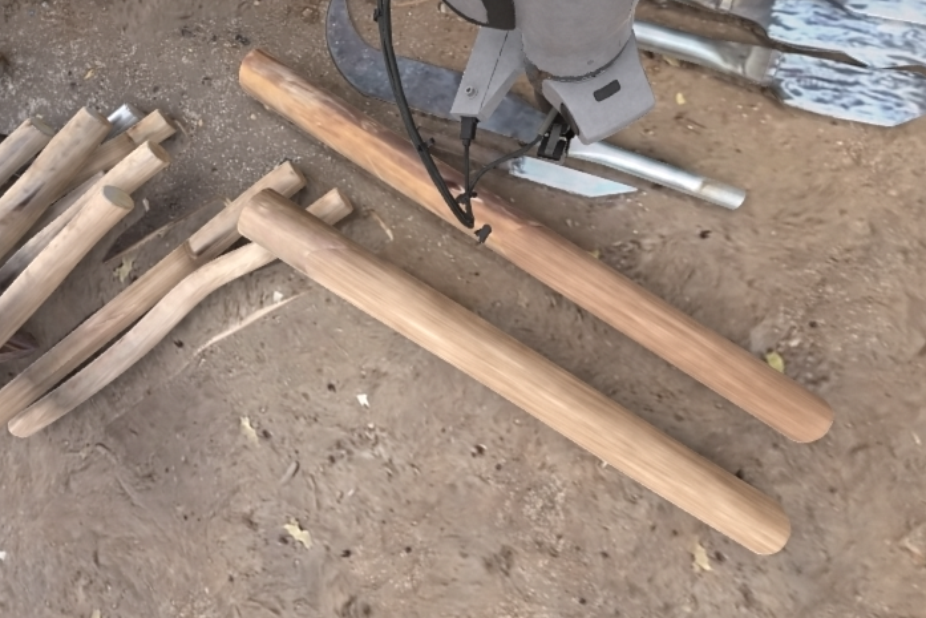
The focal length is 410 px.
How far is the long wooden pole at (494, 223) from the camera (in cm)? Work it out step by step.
Real size ≈ 85.9 cm
Endpoints: (241, 65), (827, 431)
Size in pixels = √((827 − 241)² + (431 − 65)²) = 691 px
Distance from the camera = focal length × real size ÷ size in pixels = 410 × 85.9 ÷ 691 = 51.0 cm
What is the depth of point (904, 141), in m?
0.537
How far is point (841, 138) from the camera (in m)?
0.547
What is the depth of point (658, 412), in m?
0.565
